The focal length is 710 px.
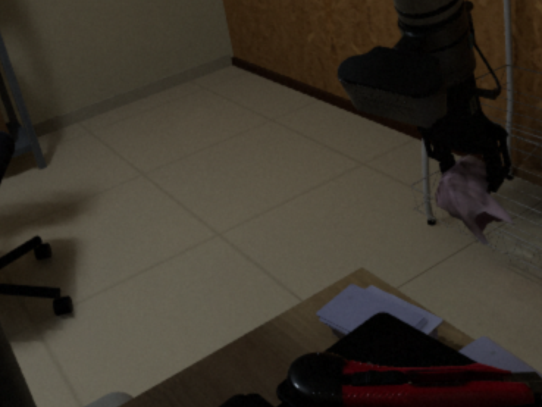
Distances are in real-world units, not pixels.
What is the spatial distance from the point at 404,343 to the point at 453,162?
33.0cm

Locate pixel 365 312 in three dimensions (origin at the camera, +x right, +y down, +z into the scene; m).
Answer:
(0.087, 0.099, 0.662)

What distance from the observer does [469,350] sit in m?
0.588

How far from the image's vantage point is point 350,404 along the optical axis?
1.442 ft

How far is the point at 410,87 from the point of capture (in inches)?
21.62

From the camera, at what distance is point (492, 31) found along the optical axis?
212.7cm

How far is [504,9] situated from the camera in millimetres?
1995

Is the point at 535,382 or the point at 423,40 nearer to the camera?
the point at 535,382

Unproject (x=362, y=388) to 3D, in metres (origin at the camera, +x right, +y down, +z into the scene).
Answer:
(0.056, 0.112, 0.441)

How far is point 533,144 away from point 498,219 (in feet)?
5.205

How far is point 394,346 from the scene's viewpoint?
19.19 inches

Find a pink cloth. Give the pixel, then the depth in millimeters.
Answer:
[454,184], 734 millimeters

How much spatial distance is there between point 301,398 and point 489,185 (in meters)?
0.378

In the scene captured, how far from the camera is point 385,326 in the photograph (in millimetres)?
505

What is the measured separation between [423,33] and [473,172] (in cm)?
19.9

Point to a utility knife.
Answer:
[348, 384]

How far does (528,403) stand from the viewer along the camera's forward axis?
0.422m
